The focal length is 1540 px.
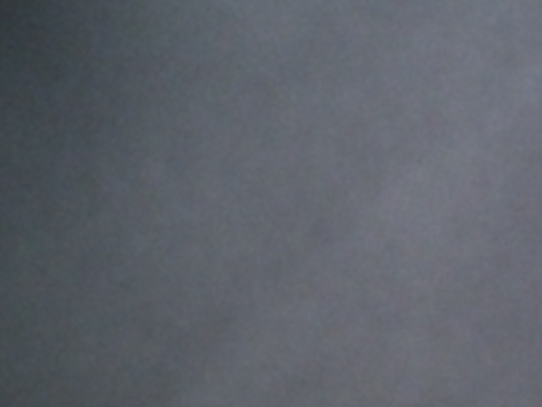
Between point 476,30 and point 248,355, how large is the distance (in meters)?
0.267

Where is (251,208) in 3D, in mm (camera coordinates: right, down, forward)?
(-13, 4, 1042)

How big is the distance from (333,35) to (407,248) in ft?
0.498

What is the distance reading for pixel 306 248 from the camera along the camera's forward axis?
40.96 inches

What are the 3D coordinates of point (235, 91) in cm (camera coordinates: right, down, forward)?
(-2.4, -7.5, 104.1)

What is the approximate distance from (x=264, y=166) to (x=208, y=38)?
3.70 inches

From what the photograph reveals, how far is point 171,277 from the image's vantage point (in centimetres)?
104.5

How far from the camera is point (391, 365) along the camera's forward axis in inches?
40.92

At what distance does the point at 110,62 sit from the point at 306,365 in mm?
243

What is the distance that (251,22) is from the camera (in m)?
1.039

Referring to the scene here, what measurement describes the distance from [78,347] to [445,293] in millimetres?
250

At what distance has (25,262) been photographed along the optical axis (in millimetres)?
1049

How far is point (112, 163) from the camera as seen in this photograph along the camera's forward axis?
1045 mm

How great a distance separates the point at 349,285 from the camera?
1.040 metres

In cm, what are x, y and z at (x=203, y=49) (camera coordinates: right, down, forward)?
(-4.6, -10.4, 104.1)

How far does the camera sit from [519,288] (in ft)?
3.395

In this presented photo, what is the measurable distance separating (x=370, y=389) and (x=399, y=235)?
10.6 cm

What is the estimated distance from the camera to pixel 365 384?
1040mm
